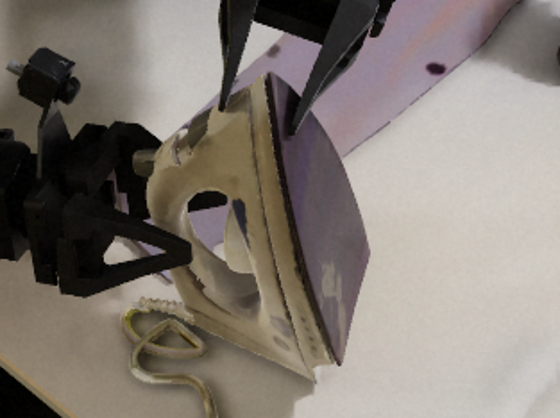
> Determine whether the white steam iron located at 242,150 or the point at 83,47 is closer to the camera.
the white steam iron located at 242,150
> How much distance separates the camera from the point at 45,197?
853 mm
> At what distance from the camera does the point at 38,327 appear?
948 mm
> I'm wondering how far the point at 83,47 is from the white steam iron located at 242,150.
386 mm
> is the point at 457,88 closer than 400 mm to the camera
True or false?
false
